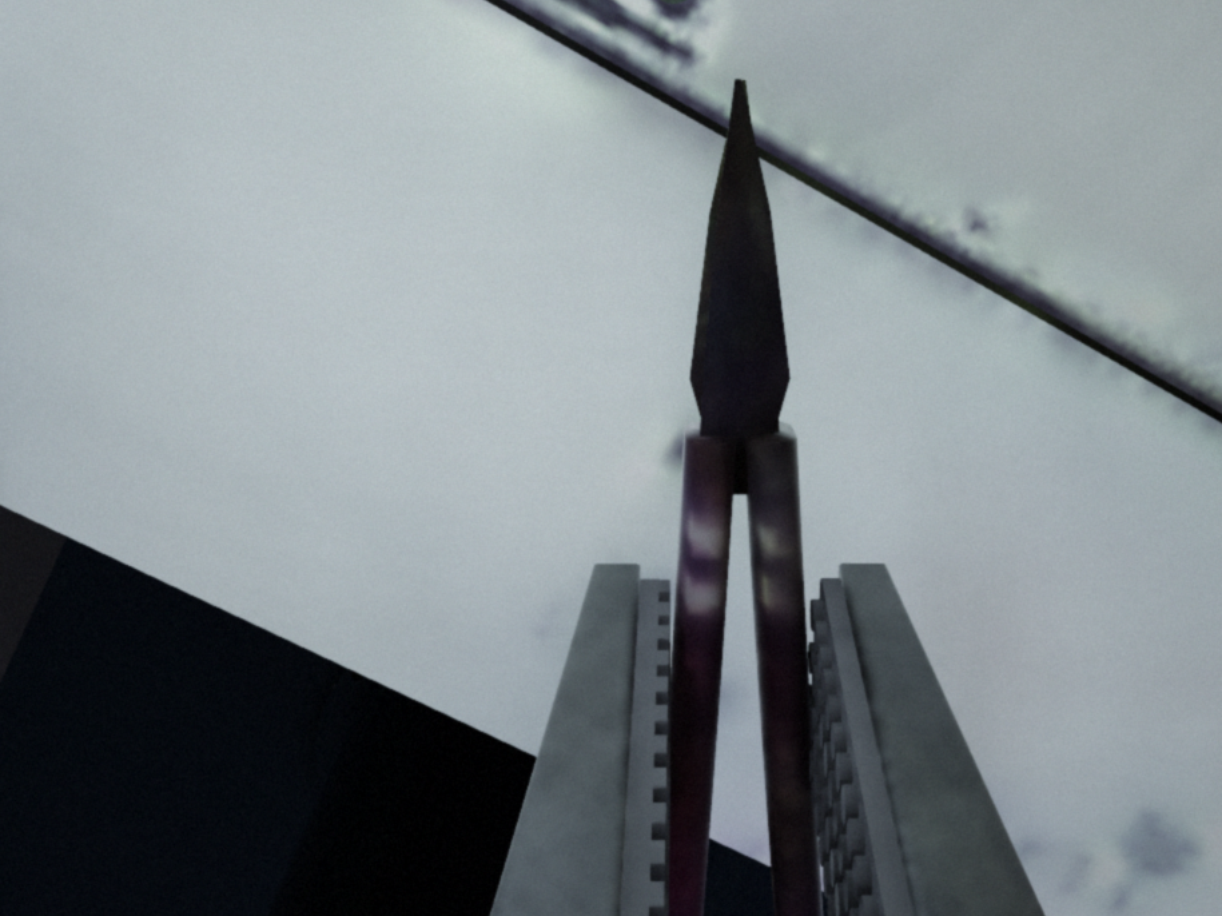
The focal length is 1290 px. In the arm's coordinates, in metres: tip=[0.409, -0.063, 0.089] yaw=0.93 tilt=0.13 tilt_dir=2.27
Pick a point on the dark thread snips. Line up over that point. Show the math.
Dark thread snips: at (743, 269)
Where the gripper would land: (709, 471)
Error right in the picture ≈ 0.001 m
Error up in the picture ≈ 0.043 m
Picture right, in the arm's axes = (cos(yaw), sin(yaw)) = (cos(0.93), sin(0.93)) = (0.598, 0.802)
Picture up, in the arm's axes = (-sin(yaw), cos(yaw)) = (-0.802, 0.598)
Move = error right × picture right + error up × picture up = 0.001 × (0.598, 0.802) + 0.043 × (-0.802, 0.598) = (-0.034, 0.027) m
New position = tip + move = (0.409, -0.063) + (-0.034, 0.027) = (0.375, -0.036) m
Length of the move = √((-0.034)² + 0.027²) = 0.043 m
Lined up before moving (within 0.02 m)? 0.043 ≥ 0.02, so no
